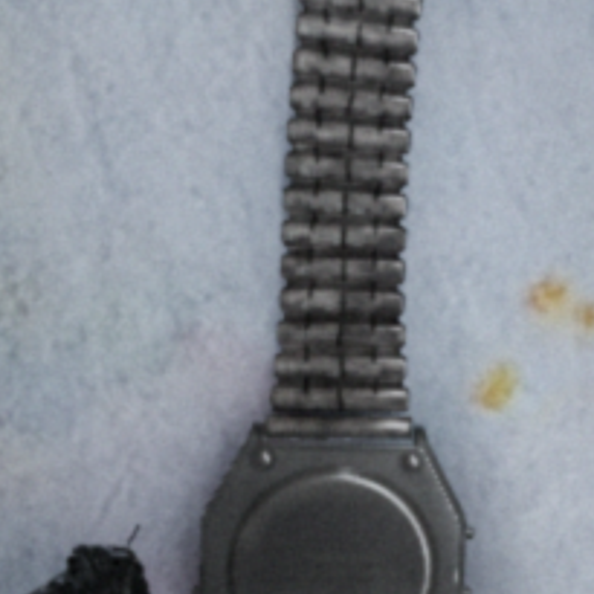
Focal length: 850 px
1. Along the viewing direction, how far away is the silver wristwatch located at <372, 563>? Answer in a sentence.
The silver wristwatch located at <372, 563> appears at a camera distance of 10.7 cm.
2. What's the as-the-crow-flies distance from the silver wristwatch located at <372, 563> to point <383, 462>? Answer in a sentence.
The distance from the silver wristwatch located at <372, 563> to point <383, 462> is 1.3 cm.
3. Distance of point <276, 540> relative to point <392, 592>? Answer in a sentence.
The distance separating point <392, 592> and point <276, 540> is roughly 1.6 cm.
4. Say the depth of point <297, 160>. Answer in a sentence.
Point <297, 160> lies at roughly 11.2 cm from the camera.
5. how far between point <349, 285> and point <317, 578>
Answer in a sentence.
distance from point <349, 285> to point <317, 578> is roughly 3.8 cm
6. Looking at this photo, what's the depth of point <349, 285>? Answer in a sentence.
Seen from the camera, point <349, 285> lies at a depth of 11.3 cm.
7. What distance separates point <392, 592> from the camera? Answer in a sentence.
Point <392, 592> lies at roughly 10.7 cm from the camera.
